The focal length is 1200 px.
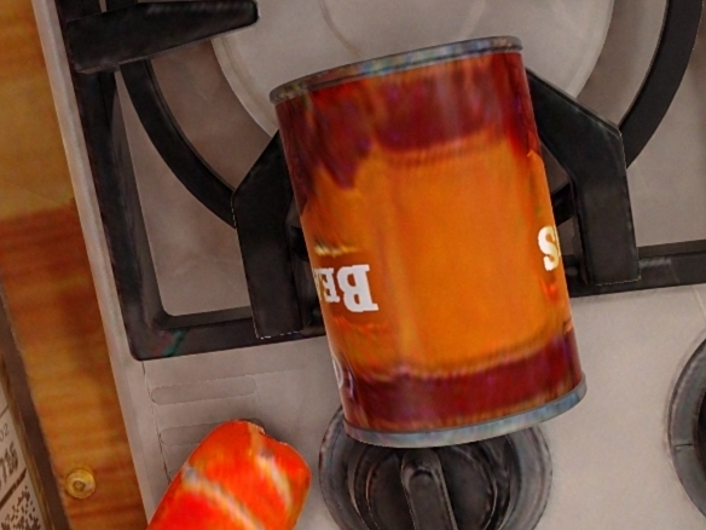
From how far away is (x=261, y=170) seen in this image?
0.236 metres

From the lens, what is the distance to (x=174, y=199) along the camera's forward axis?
260mm

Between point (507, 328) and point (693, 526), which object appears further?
point (693, 526)

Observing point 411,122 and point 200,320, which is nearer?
point 411,122

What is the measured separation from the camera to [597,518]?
0.265 meters

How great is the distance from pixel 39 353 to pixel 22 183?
1.63 inches

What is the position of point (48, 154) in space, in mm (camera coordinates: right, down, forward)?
(-70, -26, 274)

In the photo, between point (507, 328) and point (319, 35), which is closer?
point (507, 328)

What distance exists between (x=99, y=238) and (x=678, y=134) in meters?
0.124

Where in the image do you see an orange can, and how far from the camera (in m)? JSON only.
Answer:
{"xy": [468, 271], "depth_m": 0.197}

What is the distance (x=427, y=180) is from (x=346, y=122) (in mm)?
16

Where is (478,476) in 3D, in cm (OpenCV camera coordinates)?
(2.6, 4.4, 25.0)

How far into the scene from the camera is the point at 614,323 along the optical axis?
25.6 centimetres

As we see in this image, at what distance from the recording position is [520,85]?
0.674 feet

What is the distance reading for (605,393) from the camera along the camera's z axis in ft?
0.850

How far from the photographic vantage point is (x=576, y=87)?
0.244m

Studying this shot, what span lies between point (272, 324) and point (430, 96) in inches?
2.72

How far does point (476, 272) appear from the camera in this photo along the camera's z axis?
19.7cm
